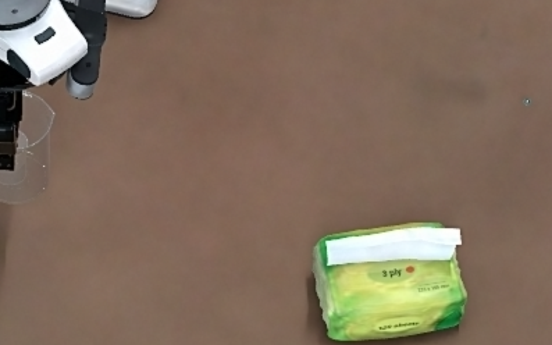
<question>Please tell me the depth of the green tissue pack at (426, 285) as seen from the camera.</question>
<answer>3.58 metres</answer>
<question>please estimate depth for point (291, 135)</question>
<answer>3.76 metres</answer>
<question>What is the distance between the green tissue pack at (426, 285) and point (337, 305), measured point to point?</question>
<answer>0.09 metres</answer>
